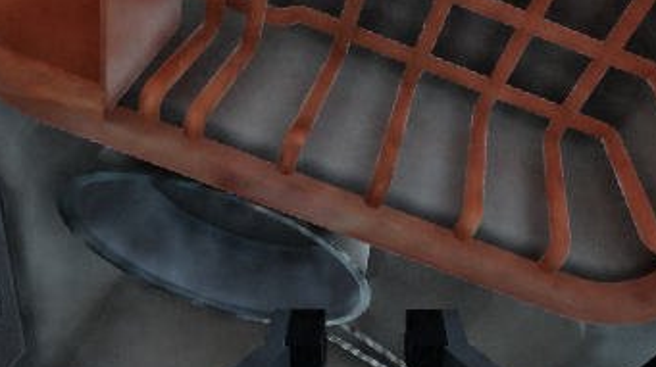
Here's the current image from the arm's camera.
Teleop check: in the wrist view, should I jog up or down to line up with the spot at <422, 83>, and how far? Use cm. Count up as positive. Answer: 6.6
What's the sideways correction so the jaws line up with the spot at <210, 225>? Use cm. Use signs: + is left. Answer: 6.1
Which way is the spot at <8, 283> from the hand, and how far along each of the hand's axes? Use cm. Use signs: + is left and up and forward. Answer: 10.7, 0.9, 0.8
Teleop check — nudging the hand 1 cm forward, would it still be short of the spot at <422, 83>? Answer: yes
Whether the spot at <422, 83> is to the gripper's right. Answer: yes
what's the forward distance to the spot at <210, 225> from the fingertips along the approach axis
Use cm. Answer: 6.1
